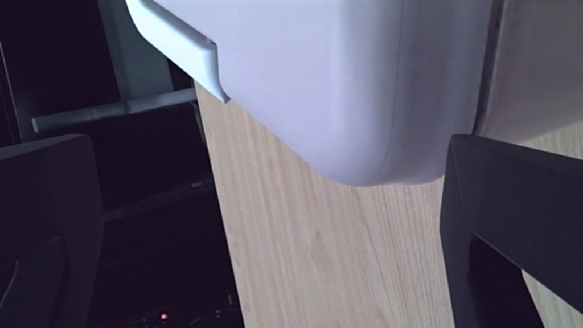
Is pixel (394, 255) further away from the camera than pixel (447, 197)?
yes

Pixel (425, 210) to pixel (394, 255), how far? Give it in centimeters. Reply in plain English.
Roughly 4.9 cm.

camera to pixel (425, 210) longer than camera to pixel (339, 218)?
no

